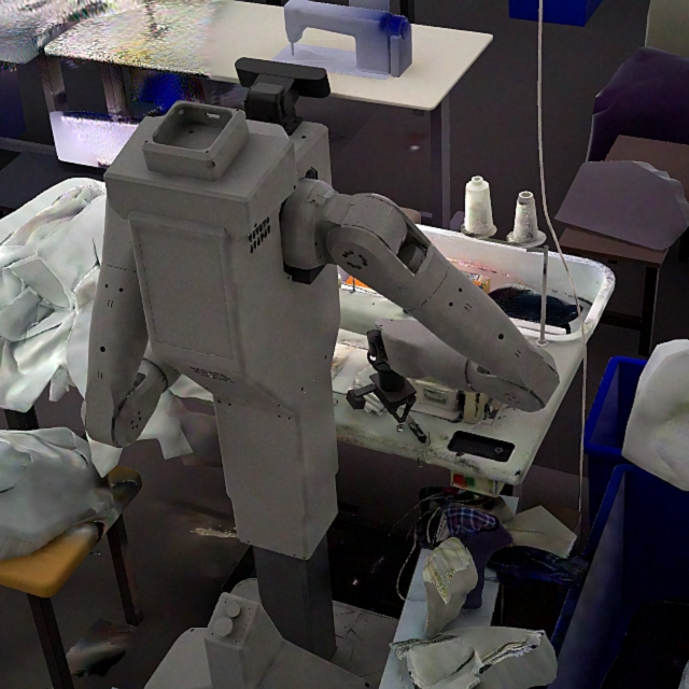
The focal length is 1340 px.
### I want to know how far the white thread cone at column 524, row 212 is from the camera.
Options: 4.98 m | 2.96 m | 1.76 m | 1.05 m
2.96 m

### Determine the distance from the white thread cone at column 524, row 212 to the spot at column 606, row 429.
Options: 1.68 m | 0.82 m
0.82 m

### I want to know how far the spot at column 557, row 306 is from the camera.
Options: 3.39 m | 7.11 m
3.39 m

